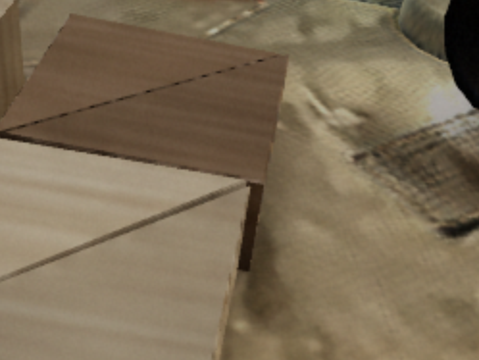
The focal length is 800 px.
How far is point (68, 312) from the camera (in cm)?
12.1
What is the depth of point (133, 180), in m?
0.146
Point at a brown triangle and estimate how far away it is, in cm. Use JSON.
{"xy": [241, 126], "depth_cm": 16.3}
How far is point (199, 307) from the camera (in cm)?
12.6
